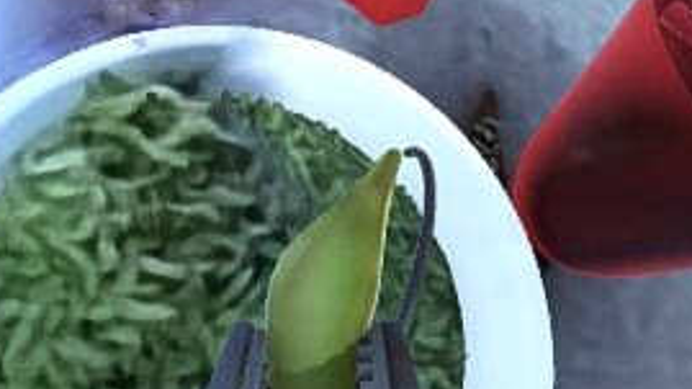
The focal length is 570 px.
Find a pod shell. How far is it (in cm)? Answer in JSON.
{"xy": [309, 307], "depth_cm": 8.4}
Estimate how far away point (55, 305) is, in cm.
35.7
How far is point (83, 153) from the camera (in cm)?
38.5
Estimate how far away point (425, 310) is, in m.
0.417
